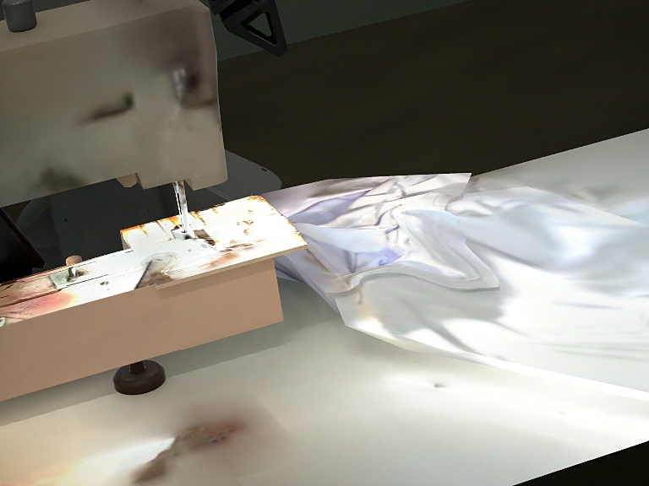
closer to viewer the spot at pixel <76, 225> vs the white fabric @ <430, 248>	The white fabric @ <430, 248>
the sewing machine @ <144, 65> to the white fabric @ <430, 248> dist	0.35 m
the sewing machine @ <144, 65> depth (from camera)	1.37 m
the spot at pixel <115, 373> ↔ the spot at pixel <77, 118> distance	0.26 m
